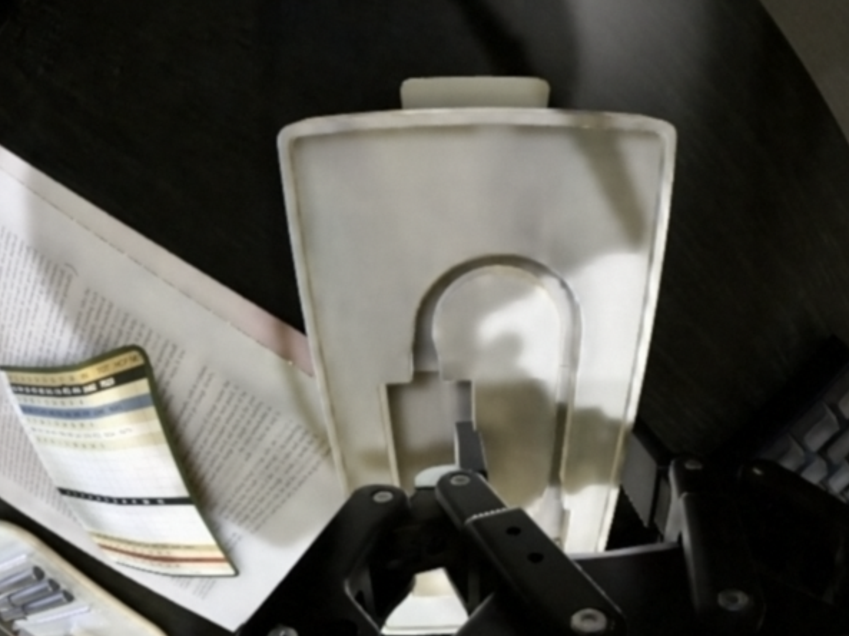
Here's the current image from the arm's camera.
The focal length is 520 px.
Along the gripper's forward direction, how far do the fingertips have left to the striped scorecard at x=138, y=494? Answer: Looks like 4.2 cm.
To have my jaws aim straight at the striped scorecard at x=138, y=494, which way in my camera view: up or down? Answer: Down in the wrist-cam view.
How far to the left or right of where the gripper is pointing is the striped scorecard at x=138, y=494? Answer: About 19.0 cm to the left, I think.
